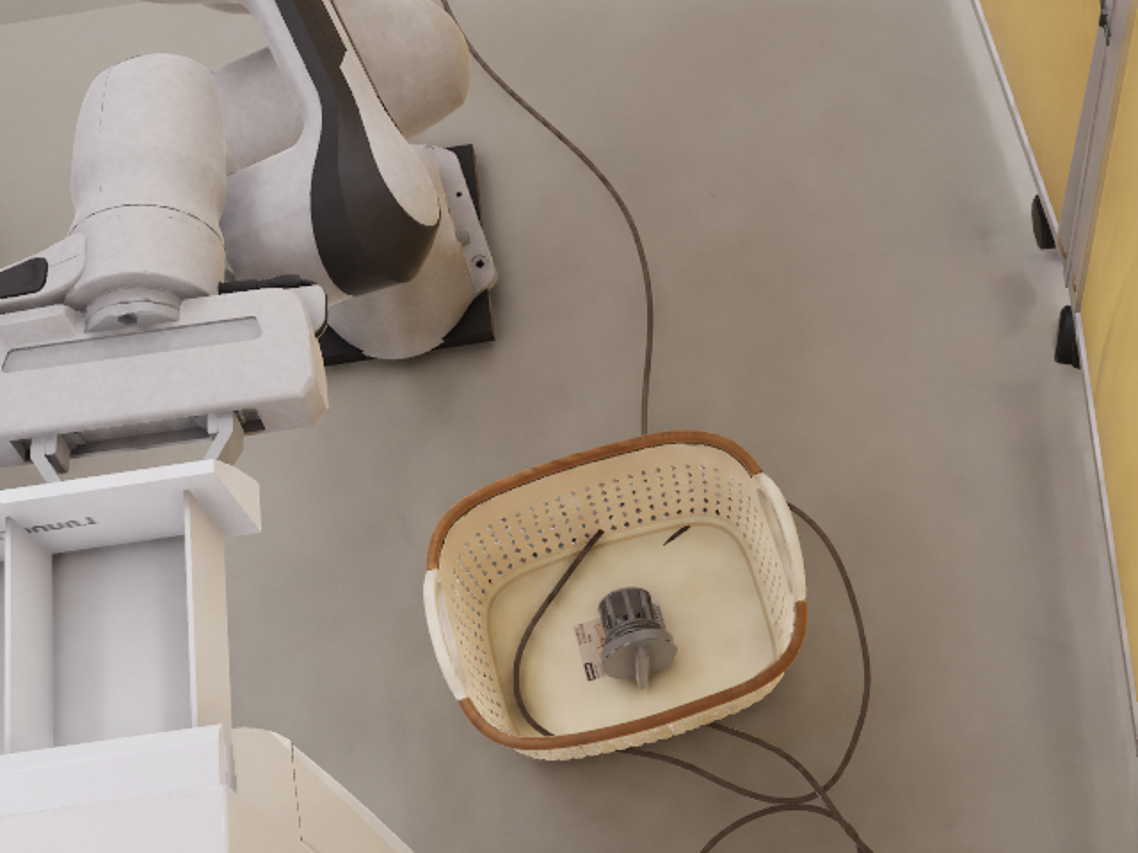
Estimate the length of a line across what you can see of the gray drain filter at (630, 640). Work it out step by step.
Real size ≈ 7.8 cm
Endpoints: (606, 595), (649, 675)
Apparent size = √((649 - 606)² + (675 - 595)²) = 91 px
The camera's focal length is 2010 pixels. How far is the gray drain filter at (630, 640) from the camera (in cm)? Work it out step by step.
Depth = focal length · real size / apparent size = 2010 · 7.8 / 91 = 172.3 cm
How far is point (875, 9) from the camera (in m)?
1.972
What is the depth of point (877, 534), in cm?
176.6
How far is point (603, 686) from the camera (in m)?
1.732
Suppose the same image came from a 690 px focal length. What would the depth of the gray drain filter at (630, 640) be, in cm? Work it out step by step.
Depth = focal length · real size / apparent size = 690 · 7.8 / 91 = 59.1 cm
